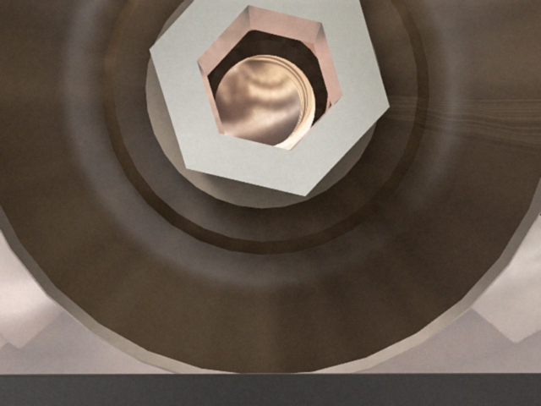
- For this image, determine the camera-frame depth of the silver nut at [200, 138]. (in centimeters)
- about 6.1 cm
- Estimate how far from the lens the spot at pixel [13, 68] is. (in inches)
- about 2.9 in
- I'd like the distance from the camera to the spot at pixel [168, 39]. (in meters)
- about 0.060 m
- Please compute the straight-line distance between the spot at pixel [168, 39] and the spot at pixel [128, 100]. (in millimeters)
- about 17 mm
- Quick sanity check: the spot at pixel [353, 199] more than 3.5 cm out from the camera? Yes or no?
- yes
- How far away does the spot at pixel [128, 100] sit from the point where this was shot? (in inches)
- about 2.9 in
